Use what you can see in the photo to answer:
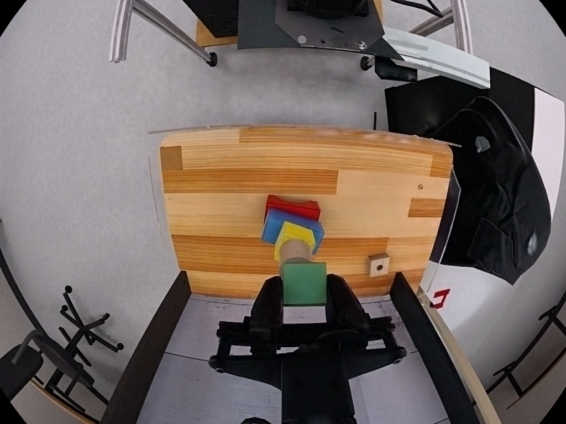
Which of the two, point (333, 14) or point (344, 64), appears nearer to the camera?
point (333, 14)

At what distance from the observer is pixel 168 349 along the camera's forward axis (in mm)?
229

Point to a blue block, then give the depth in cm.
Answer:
(270, 224), 22.7 cm

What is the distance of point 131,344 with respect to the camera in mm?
1250

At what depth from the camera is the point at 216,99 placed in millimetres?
710

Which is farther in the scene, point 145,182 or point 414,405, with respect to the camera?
point 145,182

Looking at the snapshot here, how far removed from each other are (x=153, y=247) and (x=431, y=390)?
1078 mm

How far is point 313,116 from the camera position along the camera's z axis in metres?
0.73

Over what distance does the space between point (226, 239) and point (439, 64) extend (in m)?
0.36

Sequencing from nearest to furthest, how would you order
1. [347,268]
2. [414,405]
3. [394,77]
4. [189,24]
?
1. [414,405]
2. [394,77]
3. [347,268]
4. [189,24]

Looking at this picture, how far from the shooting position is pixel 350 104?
717mm

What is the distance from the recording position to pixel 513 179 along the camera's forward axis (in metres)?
0.26

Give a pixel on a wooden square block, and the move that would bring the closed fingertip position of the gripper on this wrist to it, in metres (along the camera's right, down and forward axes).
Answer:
[375,264], offset (0.115, 0.022, 0.144)

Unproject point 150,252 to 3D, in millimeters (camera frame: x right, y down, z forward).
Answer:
(-617, 187, 937)

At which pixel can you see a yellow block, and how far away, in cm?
(284, 235), 19.8 cm

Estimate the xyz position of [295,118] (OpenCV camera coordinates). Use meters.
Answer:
(0.042, -0.318, 0.739)

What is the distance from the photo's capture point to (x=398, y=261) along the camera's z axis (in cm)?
31.4

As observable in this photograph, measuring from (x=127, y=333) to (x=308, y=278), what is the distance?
1.74 metres

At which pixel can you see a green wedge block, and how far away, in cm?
(297, 275), 14.7 cm

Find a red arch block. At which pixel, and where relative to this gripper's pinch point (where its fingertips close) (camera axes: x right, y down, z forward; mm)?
(314, 211), offset (21, -52, 98)

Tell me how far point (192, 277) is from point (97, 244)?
1.04m

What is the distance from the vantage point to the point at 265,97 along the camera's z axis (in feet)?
2.33
